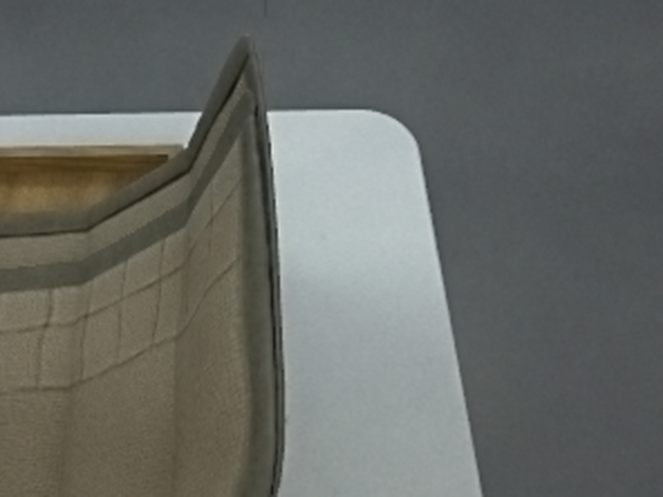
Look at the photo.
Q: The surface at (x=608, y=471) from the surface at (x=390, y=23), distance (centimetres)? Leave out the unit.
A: 123.7
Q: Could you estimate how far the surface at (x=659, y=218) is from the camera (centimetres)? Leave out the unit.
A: 135.8
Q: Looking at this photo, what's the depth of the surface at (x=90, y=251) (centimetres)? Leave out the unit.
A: 31.8
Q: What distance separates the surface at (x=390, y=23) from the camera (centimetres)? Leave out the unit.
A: 163.2
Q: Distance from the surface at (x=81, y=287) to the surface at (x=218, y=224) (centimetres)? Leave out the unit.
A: 13.4
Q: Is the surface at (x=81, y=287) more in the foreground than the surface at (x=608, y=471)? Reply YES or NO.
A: YES.
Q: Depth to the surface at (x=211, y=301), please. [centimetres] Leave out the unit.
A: 19.8
